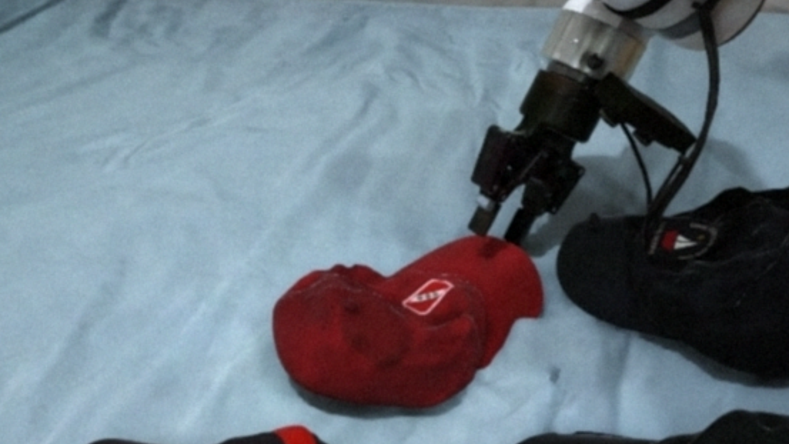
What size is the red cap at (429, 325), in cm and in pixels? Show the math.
Physical span ≈ 25.5 cm
Edge pixels: (278, 358), (543, 301)
Span in the image = √((543 − 278)² + (358 − 301)²) = 271 px
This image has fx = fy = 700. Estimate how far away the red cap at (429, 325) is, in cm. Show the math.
Depth = focal length × physical span / span in the image = 700 × 25.5 / 271 = 65.9 cm
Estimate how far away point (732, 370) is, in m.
0.588
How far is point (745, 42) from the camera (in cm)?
106.2
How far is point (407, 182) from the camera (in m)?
0.892
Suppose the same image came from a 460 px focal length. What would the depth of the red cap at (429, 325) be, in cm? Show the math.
Depth = focal length × physical span / span in the image = 460 × 25.5 / 271 = 43.3 cm
